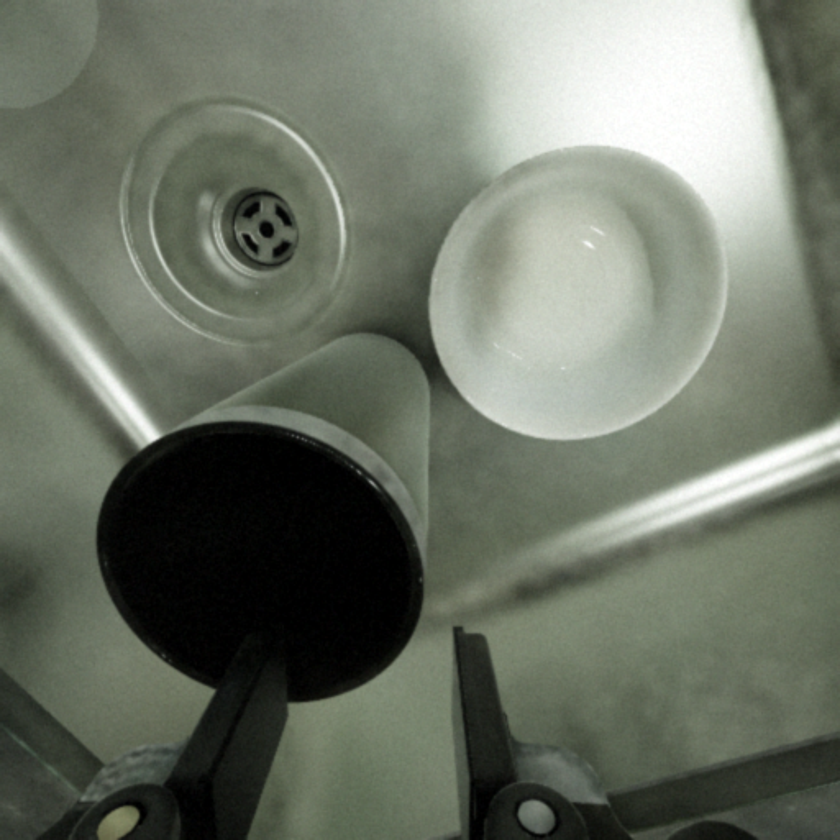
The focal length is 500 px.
Query: To aim at the cup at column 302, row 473, where should the TCP go, across and up or down?
(A) left 2 in; up 0 in (B) right 2 in; up 0 in
Result: (A)
Query: Compute the lateral displacement of the white round dish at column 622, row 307 from the center of the fingertips.
(A) right 4 in (B) left 4 in
Result: (A)
Query: The gripper needs to line up with the surface at column 799, row 89; what side-to-side move does that take?
(A) right 7 in (B) left 7 in
Result: (A)
